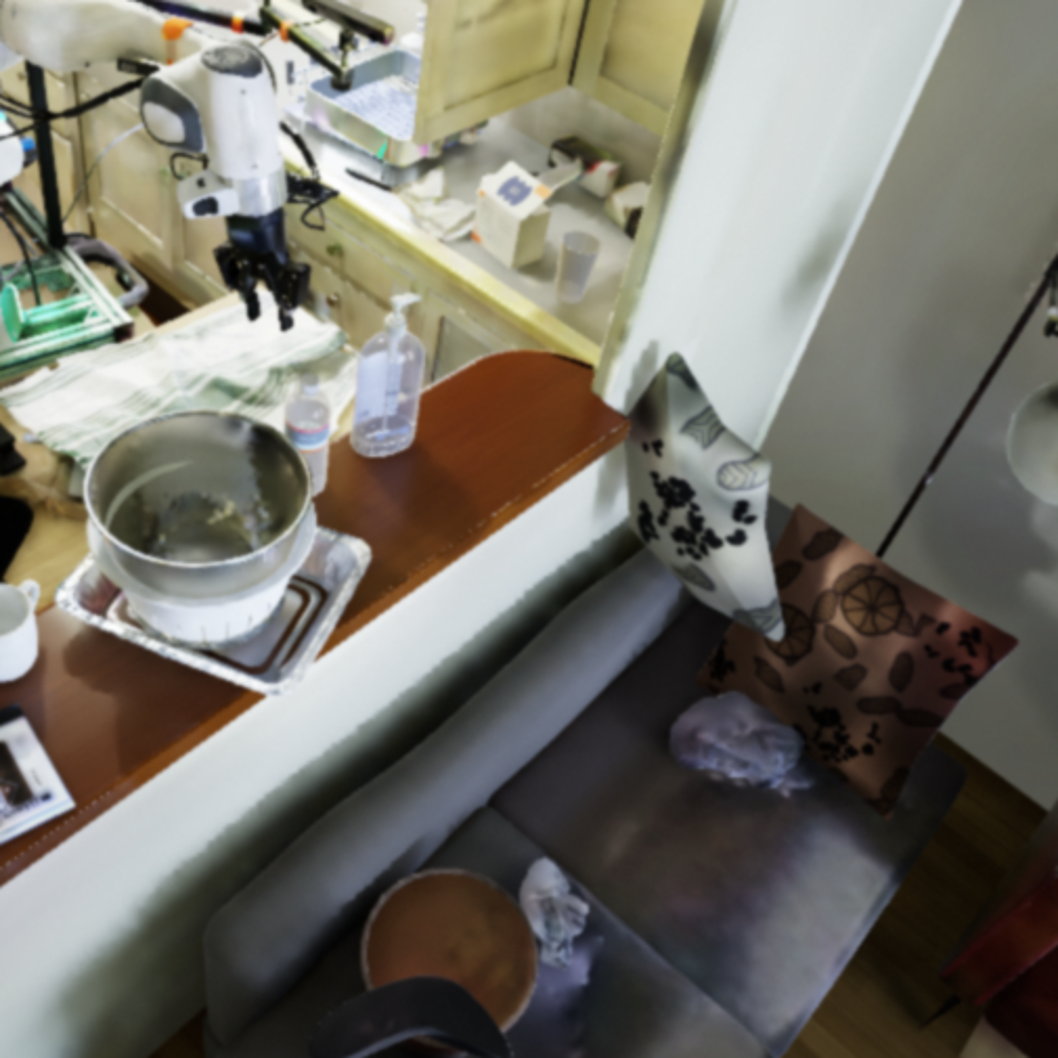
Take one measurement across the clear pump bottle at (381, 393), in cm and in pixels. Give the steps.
Actual size ~ 9.4 cm
Opposite edges: (354, 391), (418, 396)
Size in pixels = sqrt((418 - 354)**2 + (396 - 391)**2) = 64 px
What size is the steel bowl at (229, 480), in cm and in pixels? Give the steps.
Actual size ~ 25.5 cm
Opposite edges: (83, 503), (309, 503)
Size in pixels = 309 - 83 = 226 px
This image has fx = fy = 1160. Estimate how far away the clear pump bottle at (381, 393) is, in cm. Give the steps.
Depth = focal length * actual size / size in pixels = 1160 * 9.4 / 64 = 170.4 cm
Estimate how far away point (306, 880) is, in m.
1.701
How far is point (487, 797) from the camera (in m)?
2.077
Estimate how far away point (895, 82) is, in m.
2.046
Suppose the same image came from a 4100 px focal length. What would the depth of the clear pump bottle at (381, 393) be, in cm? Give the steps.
Depth = focal length * actual size / size in pixels = 4100 * 9.4 / 64 = 602.2 cm
